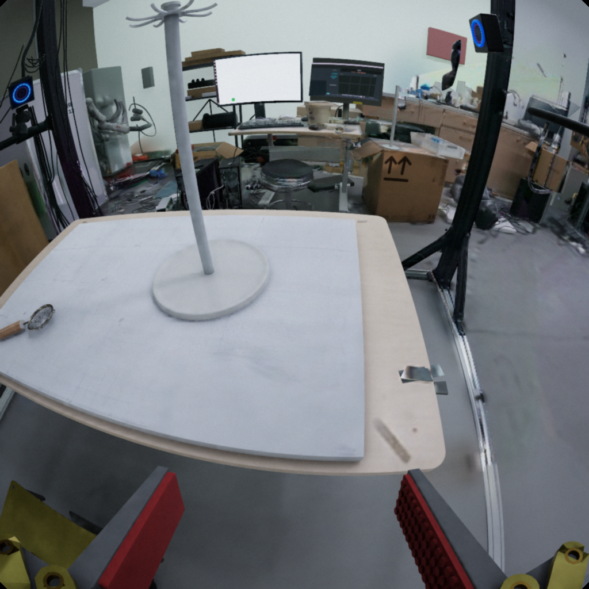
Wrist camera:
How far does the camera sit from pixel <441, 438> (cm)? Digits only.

28.7

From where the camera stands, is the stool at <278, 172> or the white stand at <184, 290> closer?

white stand

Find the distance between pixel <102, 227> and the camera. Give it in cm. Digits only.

64.5

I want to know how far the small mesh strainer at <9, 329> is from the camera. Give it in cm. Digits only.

35.0

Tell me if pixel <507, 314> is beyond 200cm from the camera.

No.

